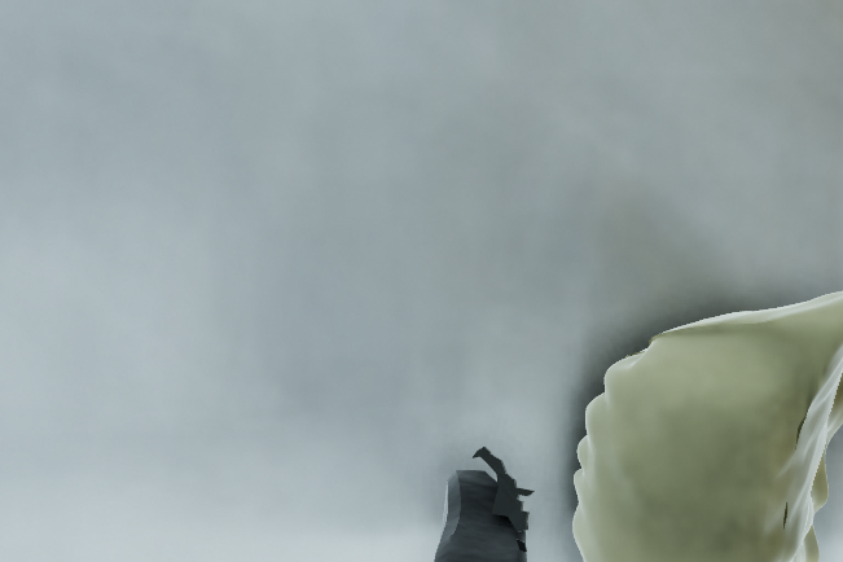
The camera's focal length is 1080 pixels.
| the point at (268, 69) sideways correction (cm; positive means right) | -5.2 |
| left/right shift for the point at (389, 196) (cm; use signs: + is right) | -3.8 |
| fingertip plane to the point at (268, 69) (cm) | 2.2 |
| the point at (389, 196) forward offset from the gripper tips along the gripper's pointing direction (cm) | 1.9 |
